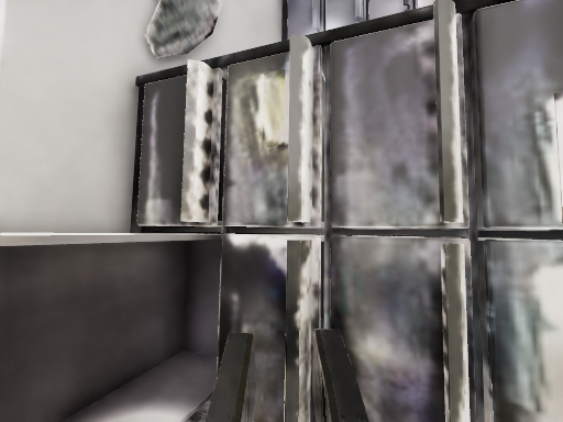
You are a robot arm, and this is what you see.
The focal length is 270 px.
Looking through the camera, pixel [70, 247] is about 9.8 cm away.
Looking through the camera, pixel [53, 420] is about 9.2 cm away.
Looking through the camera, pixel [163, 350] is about 13.8 cm away.
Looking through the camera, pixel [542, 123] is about 7.6 cm away.
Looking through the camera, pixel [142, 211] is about 12.5 cm away.
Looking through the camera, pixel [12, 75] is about 9.2 cm away.
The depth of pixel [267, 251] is 10.2 cm.
